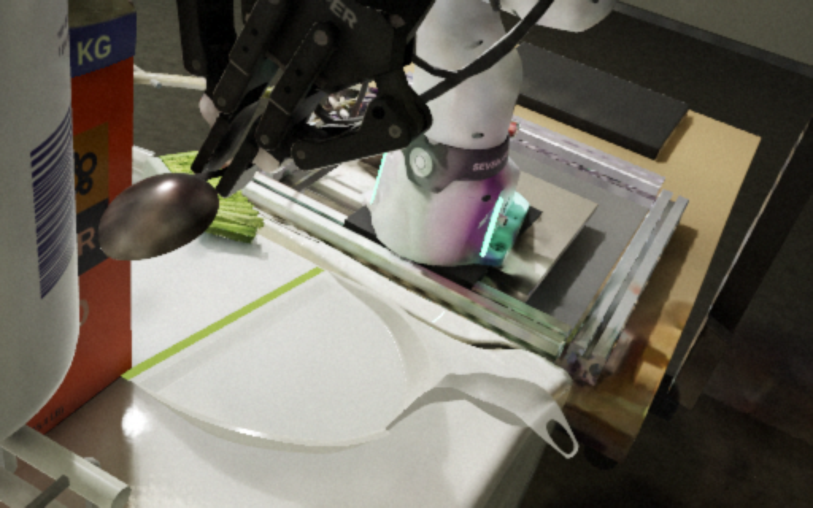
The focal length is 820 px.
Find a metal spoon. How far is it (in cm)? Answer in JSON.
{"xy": [161, 202], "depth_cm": 34.4}
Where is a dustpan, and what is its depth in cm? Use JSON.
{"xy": [261, 375], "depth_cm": 60.3}
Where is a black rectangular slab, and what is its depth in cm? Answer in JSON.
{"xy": [575, 107], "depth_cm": 139.3}
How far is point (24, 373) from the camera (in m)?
0.153
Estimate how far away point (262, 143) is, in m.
0.361
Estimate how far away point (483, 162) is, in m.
0.854
